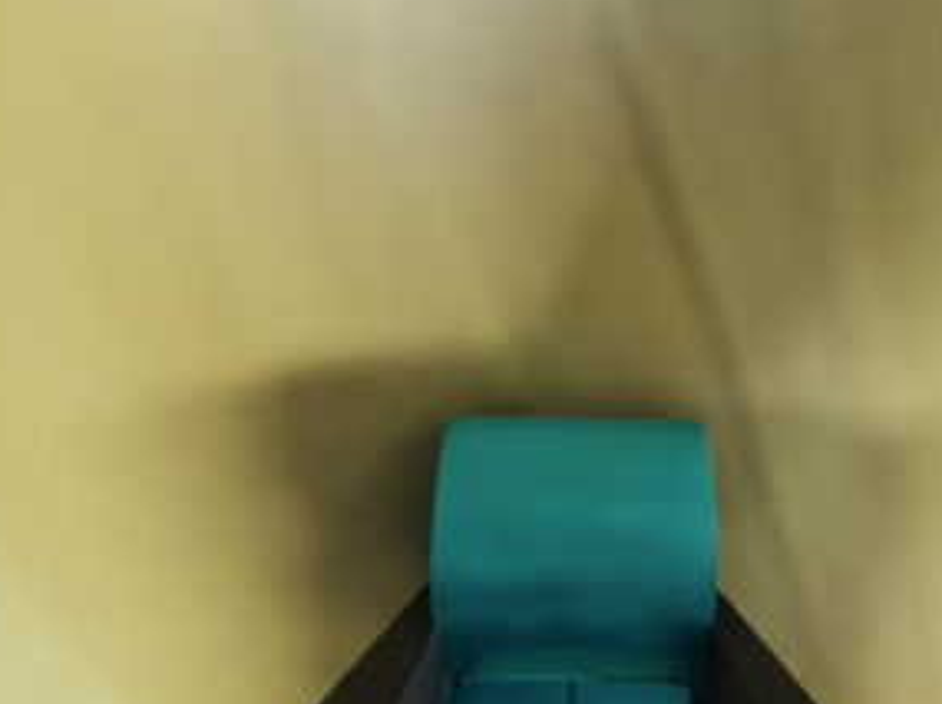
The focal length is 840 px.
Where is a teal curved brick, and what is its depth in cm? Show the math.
Pixel: (596, 672)
Opposite edges: (436, 621), (713, 621)
Size in the image = 713 - 436 = 277 px
Physical size: about 3.1 cm
Depth = focal length * physical size / size in the image = 840 * 3.1 / 277 = 9.4 cm
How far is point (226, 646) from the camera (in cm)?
12.3
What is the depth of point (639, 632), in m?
0.094
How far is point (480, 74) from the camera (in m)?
0.086
